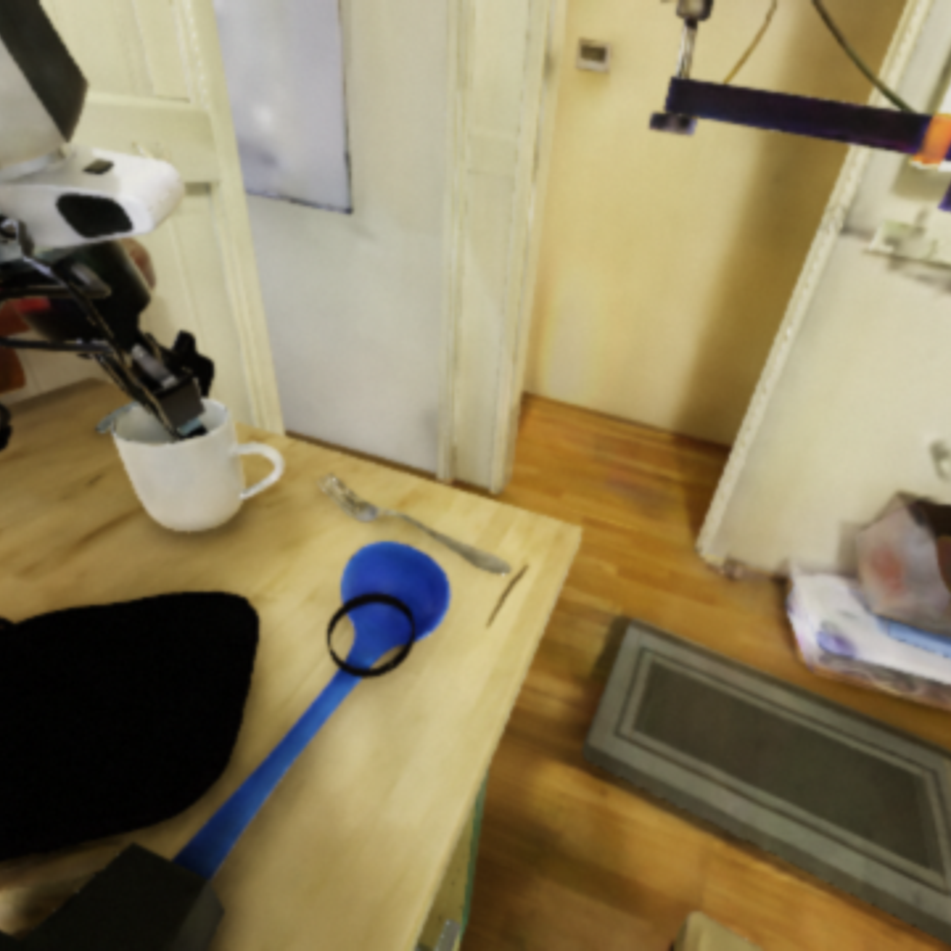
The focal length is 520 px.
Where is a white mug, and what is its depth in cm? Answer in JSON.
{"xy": [194, 495], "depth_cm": 43.1}
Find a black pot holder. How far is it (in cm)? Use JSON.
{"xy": [14, 754], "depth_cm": 29.2}
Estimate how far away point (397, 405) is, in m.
2.048
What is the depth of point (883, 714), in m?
1.495
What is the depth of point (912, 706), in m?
1.532
